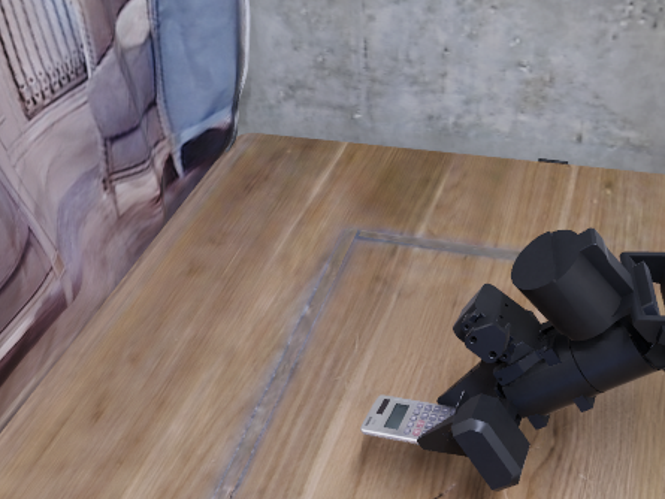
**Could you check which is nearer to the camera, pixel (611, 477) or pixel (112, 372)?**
Pixel (611, 477)

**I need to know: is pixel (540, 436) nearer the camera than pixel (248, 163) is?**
Yes

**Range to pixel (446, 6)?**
1.201 m

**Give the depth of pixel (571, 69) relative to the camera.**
1.192 m

